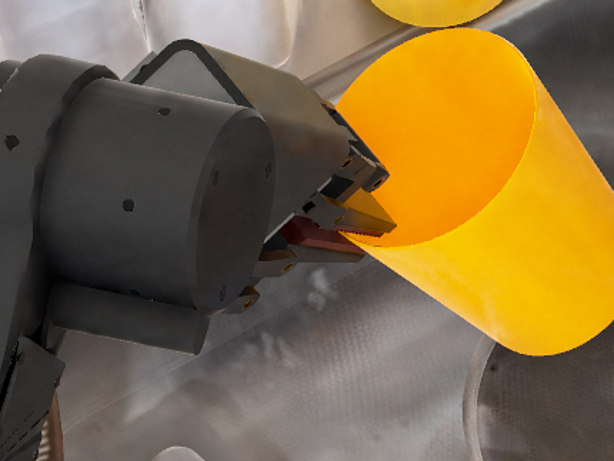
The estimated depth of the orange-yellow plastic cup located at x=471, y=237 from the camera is 5 feet.
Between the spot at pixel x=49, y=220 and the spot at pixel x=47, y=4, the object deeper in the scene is the spot at pixel x=47, y=4.
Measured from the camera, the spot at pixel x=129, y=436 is 6 feet away.
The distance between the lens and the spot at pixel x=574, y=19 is 6 feet.
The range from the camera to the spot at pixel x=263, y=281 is 6 feet.
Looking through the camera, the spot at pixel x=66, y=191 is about 4 feet away.
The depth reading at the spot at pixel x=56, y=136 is 4 feet.
